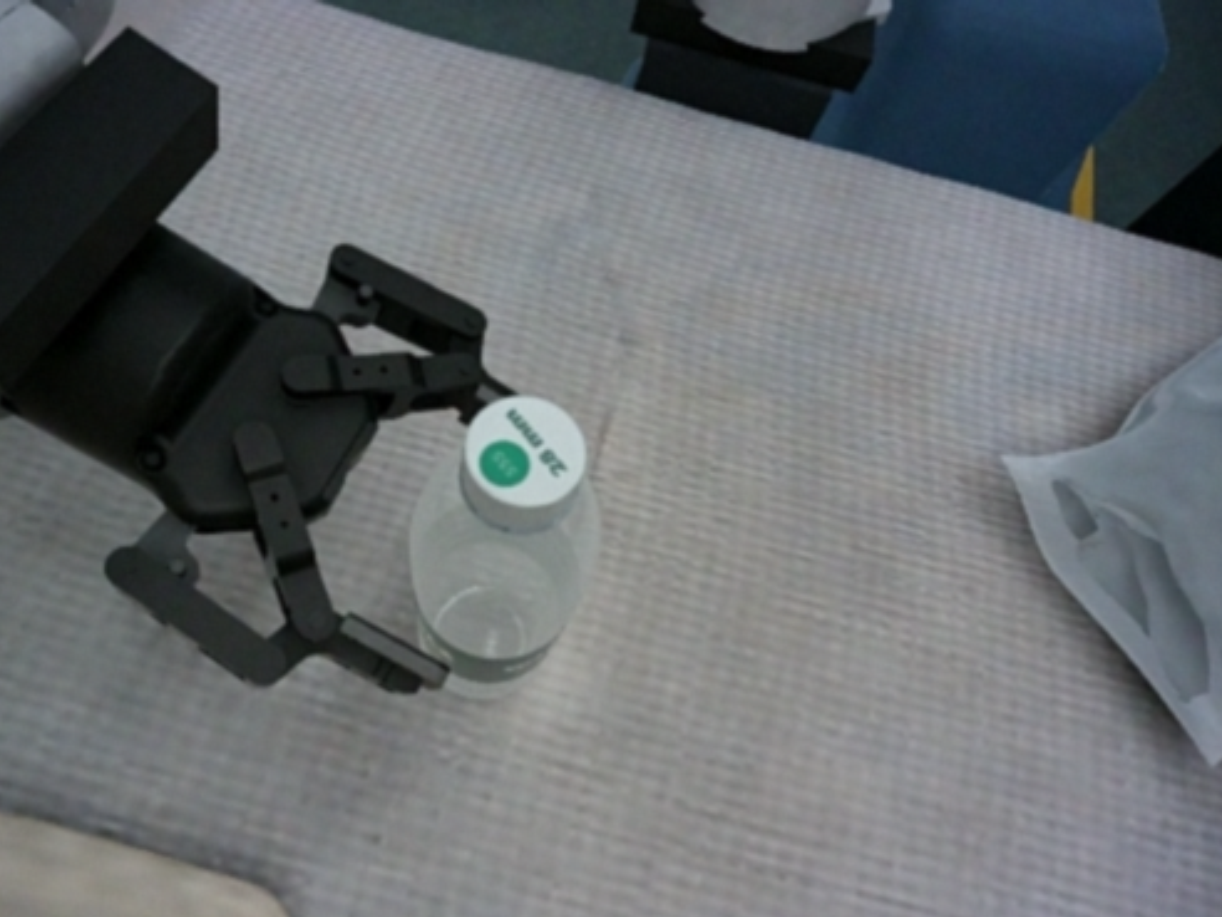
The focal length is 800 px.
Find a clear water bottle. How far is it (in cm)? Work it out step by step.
Pixel: (493, 595)
Endpoints: (410, 559), (583, 598)
Apparent size = sqrt((583 - 410)^2 + (598 - 559)^2) = 177 px
Physical size ≈ 5.4 cm
Depth = focal length * physical size / apparent size = 800 * 5.4 / 177 = 24.4 cm
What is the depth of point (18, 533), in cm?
39.2
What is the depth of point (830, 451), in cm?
46.4
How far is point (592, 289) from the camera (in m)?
0.489
